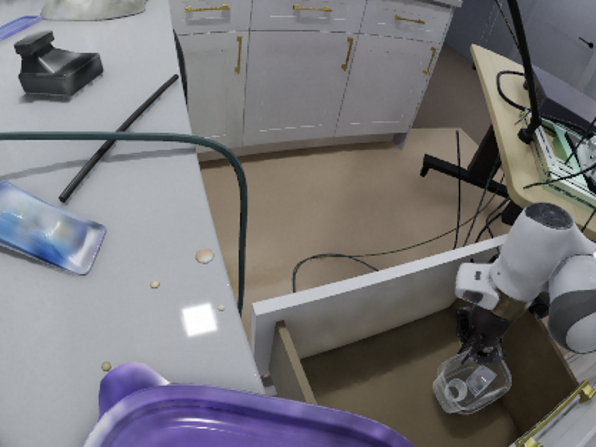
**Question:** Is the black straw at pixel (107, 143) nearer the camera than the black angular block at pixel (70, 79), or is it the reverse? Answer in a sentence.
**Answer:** The black straw is nearer.

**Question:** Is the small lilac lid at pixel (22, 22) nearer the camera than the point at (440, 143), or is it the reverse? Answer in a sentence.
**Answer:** The small lilac lid at pixel (22, 22) is nearer.

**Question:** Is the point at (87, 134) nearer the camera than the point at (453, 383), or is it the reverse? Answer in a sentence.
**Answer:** The point at (87, 134) is nearer.

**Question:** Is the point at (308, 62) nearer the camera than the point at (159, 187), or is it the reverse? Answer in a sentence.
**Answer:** The point at (159, 187) is nearer.

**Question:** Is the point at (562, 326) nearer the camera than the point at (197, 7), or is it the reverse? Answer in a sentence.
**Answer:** The point at (562, 326) is nearer.

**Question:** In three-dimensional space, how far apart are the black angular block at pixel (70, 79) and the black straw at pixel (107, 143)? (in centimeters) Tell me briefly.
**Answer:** approx 12.9 cm

